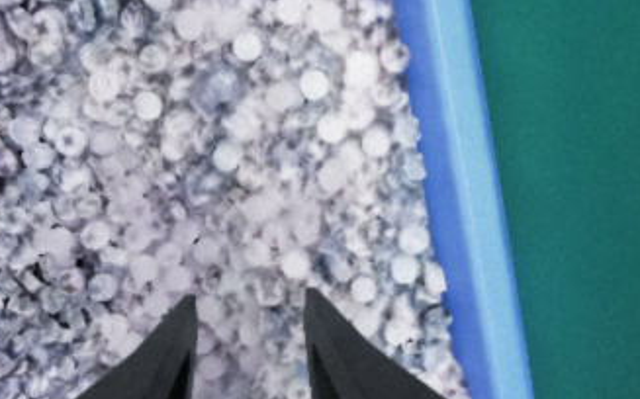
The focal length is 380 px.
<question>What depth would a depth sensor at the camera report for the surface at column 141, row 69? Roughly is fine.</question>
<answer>That's 0.14 metres.</answer>
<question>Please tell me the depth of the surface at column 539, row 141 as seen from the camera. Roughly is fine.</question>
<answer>0.19 metres or so.</answer>
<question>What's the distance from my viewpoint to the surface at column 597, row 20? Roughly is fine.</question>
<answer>It's about 0.18 metres away.</answer>
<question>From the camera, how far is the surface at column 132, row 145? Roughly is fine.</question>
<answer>It's 0.15 metres away.</answer>
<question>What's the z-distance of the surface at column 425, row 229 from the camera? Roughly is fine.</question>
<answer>About 0.18 metres.</answer>
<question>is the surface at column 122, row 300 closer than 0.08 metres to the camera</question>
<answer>no</answer>
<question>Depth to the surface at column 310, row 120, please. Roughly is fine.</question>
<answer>Somewhere near 0.15 metres.</answer>
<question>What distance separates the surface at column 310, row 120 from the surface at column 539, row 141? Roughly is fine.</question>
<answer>approx 0.11 metres</answer>
